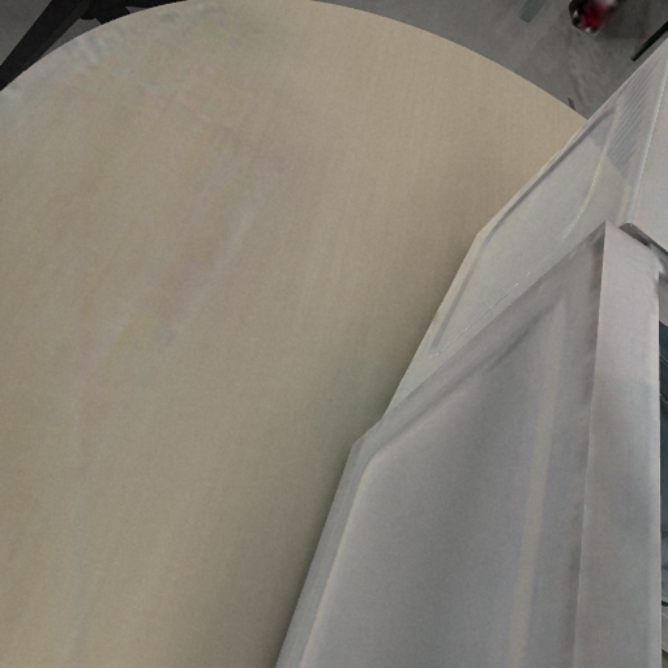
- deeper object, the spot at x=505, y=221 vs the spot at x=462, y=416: spot at x=505, y=221
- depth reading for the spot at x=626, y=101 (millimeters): 498
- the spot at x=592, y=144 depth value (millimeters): 514
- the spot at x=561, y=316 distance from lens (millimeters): 309
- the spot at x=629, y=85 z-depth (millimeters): 525
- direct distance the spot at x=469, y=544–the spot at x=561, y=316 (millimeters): 104
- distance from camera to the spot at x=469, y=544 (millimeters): 274
